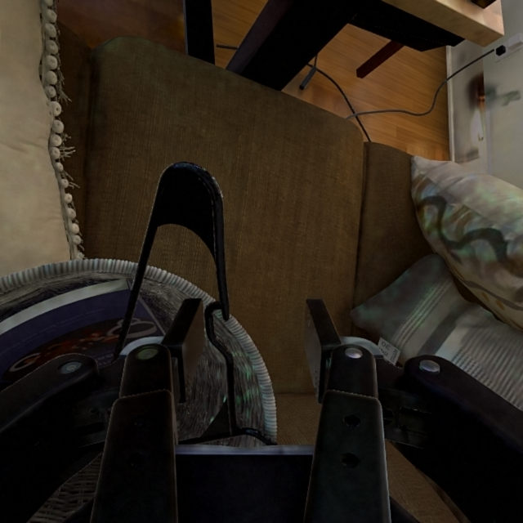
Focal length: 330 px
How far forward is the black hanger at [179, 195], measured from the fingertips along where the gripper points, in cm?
Roughly 8.3 cm ahead of the tips.
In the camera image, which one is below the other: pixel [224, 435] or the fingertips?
In the camera image, pixel [224, 435] is below the fingertips.
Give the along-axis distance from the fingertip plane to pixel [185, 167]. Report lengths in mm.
Looks like 74 mm.
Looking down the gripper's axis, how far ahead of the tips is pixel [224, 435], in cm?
Roughly 11.5 cm ahead of the tips.
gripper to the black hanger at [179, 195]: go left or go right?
It's left for the black hanger at [179, 195].
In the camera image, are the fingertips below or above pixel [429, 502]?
In the camera image, the fingertips are above pixel [429, 502].
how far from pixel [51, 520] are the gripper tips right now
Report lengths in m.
Distance is 0.352 m.
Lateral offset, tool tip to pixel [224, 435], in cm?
Looks like 3.1 cm to the left.
